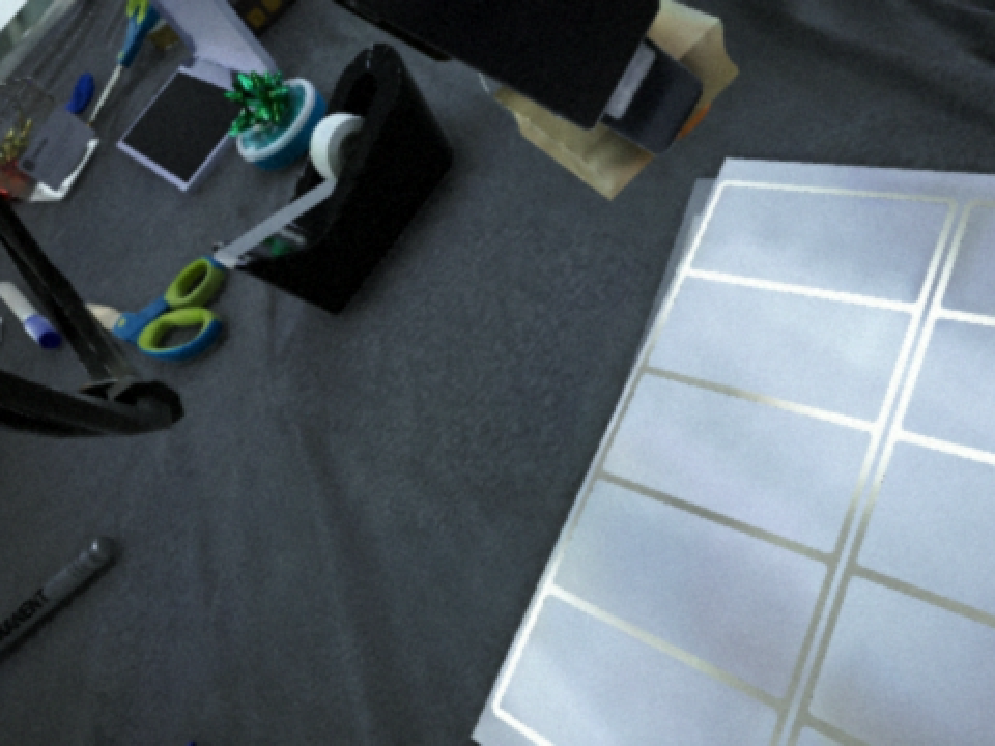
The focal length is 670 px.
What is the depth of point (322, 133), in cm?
38.6
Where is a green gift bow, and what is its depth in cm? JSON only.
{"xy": [258, 92], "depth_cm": 49.8}
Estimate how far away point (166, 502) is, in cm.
41.4
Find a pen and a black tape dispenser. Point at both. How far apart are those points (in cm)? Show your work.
Pen: at (67, 581), depth ≈ 40.6 cm
Black tape dispenser: at (320, 255), depth ≈ 38.6 cm
Difference in the image plane ≈ 25.1 cm
Depth difference = 40.6 - 38.6 = 2.0 cm
Distance = sqrt(difference in the image plane^2 + depth difference^2) = sqrt(25.1^2 + 2.0^2) = 25.2 cm
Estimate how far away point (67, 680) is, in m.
0.39
